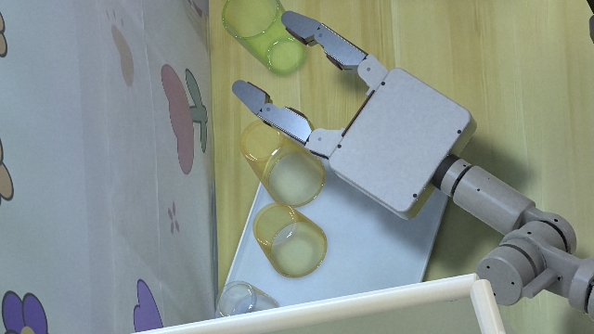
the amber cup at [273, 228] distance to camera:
2.93 meters
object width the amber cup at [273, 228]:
0.08 meters
